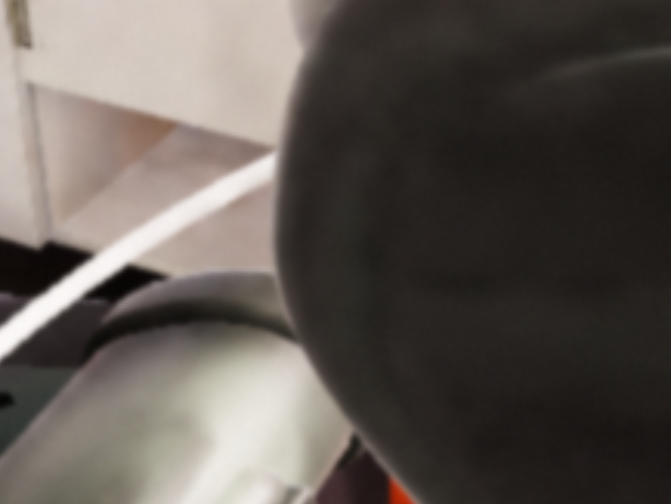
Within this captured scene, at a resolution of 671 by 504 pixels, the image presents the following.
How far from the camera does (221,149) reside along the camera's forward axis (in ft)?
2.930

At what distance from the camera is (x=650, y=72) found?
98mm

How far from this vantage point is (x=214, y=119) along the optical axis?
70.7 centimetres

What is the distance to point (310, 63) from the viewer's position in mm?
108

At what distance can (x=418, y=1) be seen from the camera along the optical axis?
0.325 feet

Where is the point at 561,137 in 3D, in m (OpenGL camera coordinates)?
(0.017, 0.008, -0.105)

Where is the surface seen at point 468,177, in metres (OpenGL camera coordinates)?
(0.010, 0.006, -0.107)

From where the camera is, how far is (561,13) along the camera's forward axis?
92 millimetres

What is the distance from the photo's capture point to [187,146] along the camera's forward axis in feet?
2.943

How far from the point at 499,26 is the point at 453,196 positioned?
17 mm

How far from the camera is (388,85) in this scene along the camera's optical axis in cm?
10.1

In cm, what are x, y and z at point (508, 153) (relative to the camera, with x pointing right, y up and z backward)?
(1.3, 0.7, -10.5)

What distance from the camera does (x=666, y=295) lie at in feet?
0.384
